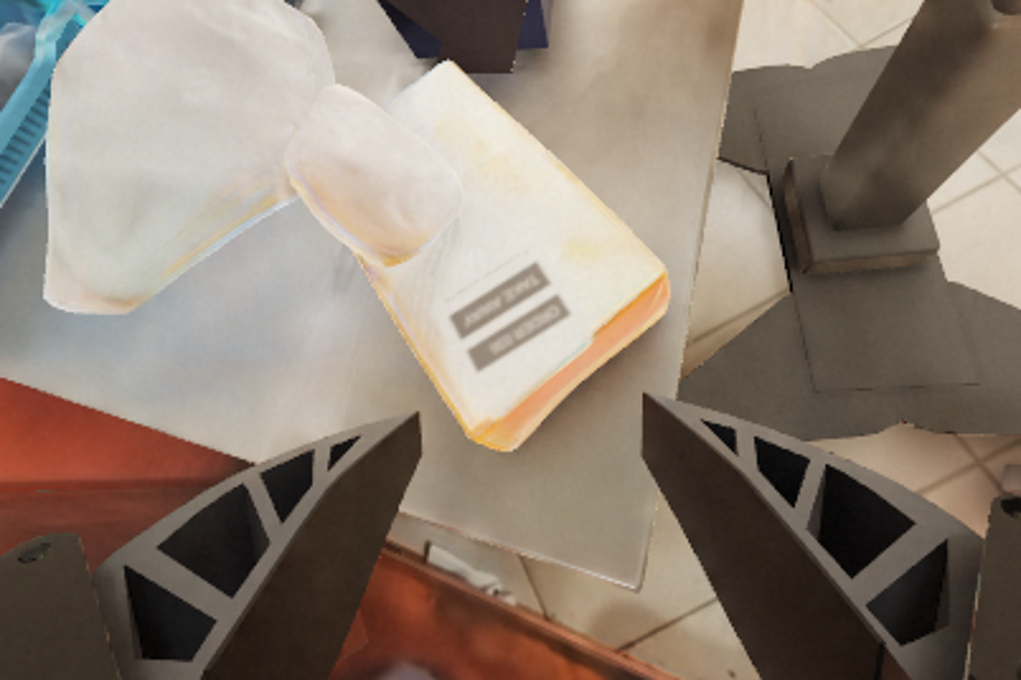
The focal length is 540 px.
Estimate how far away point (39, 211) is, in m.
0.437
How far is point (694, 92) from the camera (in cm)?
33.8
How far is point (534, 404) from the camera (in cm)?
25.4
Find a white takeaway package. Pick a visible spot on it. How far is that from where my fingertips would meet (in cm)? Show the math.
Where the fingertips would meet: at (530, 429), depth ≈ 11.9 cm
White takeaway package: at (493, 300), depth ≈ 25.2 cm
Ahead = object depth − fingertip depth = 25.2 − 11.9 = 13.3 cm
Right of the fingertips ≈ -1.3 cm
Down from the fingertips ≈ -2.2 cm
Distance = √(ahead² + right² + down²) = √(13.3² + (-1.3)² + (-2.2)²) = 13.5 cm
